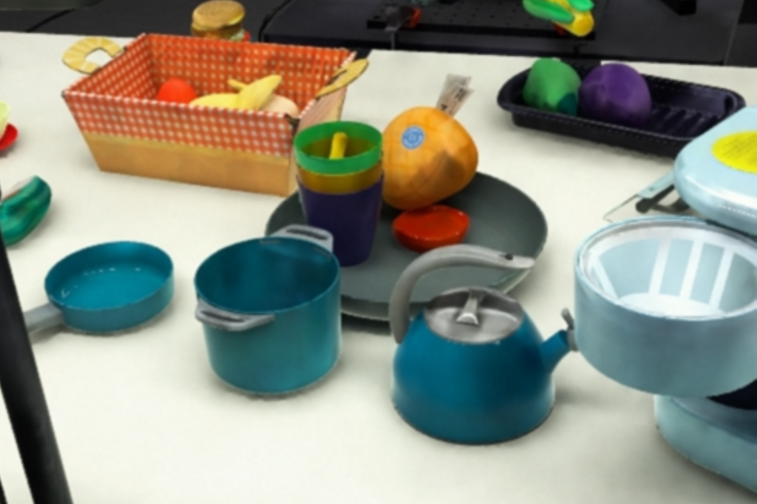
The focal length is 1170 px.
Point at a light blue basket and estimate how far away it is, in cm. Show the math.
Position in the image: (717, 272)
Edge pixels: (668, 219), (668, 316)
Size in pixels = 316 − 219 = 97 px
Physical size ≈ 6.0 cm
Distance from the camera = focal length × physical size / size in pixels = 1170 × 6.0 / 97 = 72.4 cm
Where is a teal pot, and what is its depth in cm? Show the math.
Position in the image: (275, 288)
Edge pixels: (195, 313), (340, 307)
Size in pixels = √((340 − 195)² + (313 − 307)²) = 145 px
Physical size ≈ 11.4 cm
Distance from the camera = focal length × physical size / size in pixels = 1170 × 11.4 / 145 = 92.0 cm
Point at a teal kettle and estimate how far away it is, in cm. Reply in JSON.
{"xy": [474, 397], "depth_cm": 82.2}
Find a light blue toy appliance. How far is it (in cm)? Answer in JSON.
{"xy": [676, 361], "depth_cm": 64.4}
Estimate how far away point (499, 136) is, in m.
1.27
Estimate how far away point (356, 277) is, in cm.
103.3
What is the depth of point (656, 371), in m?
0.65
